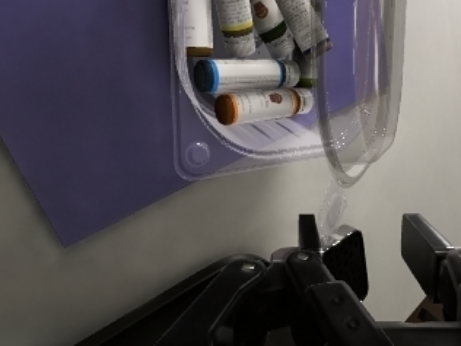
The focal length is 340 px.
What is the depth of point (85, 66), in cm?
19.8
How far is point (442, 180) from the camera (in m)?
0.491
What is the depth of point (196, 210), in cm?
25.9
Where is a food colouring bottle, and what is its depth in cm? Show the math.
Position in the image: (273, 75)
Edge pixels: (192, 76), (285, 76)
Apparent span = 285 − 192 = 93 px
True span ≈ 6.7 cm
Depth = focal length × true span ÷ apparent span = 340 × 6.7 ÷ 93 = 24.5 cm
